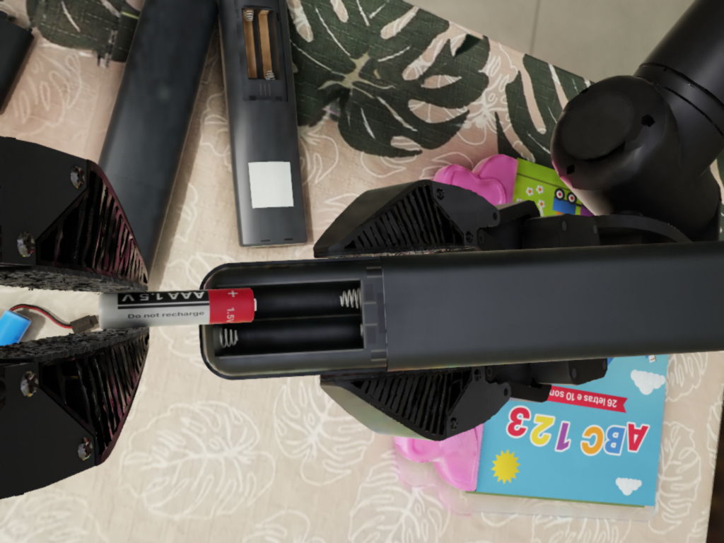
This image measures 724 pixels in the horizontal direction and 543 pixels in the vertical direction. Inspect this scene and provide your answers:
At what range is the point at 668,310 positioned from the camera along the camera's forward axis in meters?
0.22

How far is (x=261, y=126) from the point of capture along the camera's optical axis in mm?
446

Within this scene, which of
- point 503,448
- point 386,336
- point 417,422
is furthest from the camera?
point 503,448

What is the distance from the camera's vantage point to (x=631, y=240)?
1.321 ft

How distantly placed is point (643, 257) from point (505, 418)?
30.7 centimetres

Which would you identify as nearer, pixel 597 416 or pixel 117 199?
pixel 117 199

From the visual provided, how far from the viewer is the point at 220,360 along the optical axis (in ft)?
0.71

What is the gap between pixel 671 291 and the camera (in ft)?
0.73

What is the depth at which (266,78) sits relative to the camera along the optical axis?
1.490 ft

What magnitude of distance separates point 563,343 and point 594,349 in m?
0.01

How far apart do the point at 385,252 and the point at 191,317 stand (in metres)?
0.07

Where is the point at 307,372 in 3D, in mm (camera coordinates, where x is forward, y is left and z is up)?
(224, 18, -34)

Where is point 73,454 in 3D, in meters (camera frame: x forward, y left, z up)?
(0.139, 0.059, -0.038)

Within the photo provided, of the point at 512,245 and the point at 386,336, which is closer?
the point at 386,336

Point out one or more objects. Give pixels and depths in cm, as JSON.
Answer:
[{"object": "blue battery pack", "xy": [18, 322], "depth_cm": 38.8}, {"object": "dark grey remote", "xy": [155, 142], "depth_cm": 41.8}, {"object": "slim black remote", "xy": [293, 321], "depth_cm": 22.7}]

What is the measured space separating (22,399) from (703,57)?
16.29 inches

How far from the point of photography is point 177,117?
42.5 cm

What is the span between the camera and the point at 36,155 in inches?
5.16
